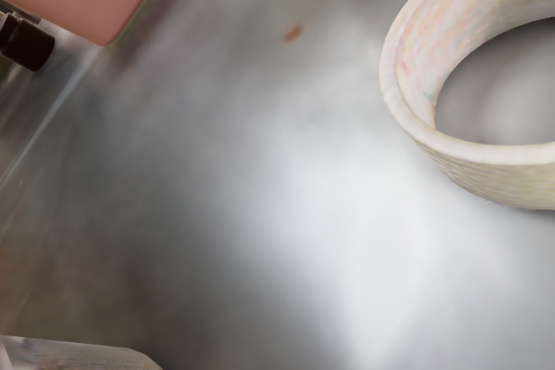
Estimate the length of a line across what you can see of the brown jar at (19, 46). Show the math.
Real size ≈ 8.1 cm
Edges: (12, 60), (32, 24)
Size in pixels = √((32 − 12)² + (60 − 24)²) = 41 px
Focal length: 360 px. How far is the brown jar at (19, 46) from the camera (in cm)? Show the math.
Distance = focal length × real size / size in pixels = 360 × 8.1 / 41 = 71.1 cm
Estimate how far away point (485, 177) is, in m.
0.12
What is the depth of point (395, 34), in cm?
14.1
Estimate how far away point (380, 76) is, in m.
0.14
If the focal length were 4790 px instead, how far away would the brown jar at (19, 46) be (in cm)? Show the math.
Distance = focal length × real size / size in pixels = 4790 × 8.1 / 41 = 946.3 cm
